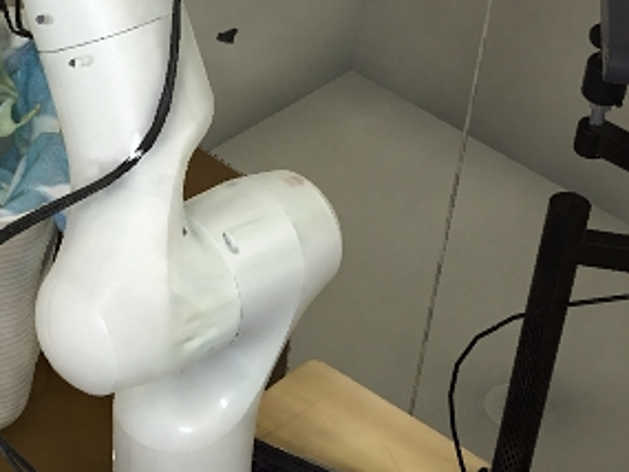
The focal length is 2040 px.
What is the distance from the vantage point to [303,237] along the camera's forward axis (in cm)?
149.2

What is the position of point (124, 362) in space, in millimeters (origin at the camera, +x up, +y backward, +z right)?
(-88, -1411, -132)

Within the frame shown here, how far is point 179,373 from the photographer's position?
1542 mm

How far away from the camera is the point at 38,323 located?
4.703 ft

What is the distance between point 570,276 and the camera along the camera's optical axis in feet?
5.53

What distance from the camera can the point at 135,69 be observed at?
1407 millimetres

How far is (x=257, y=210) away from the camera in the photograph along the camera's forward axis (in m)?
1.48

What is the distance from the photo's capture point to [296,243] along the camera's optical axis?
1.49 metres

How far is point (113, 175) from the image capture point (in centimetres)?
140.4

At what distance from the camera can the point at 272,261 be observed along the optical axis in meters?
1.47
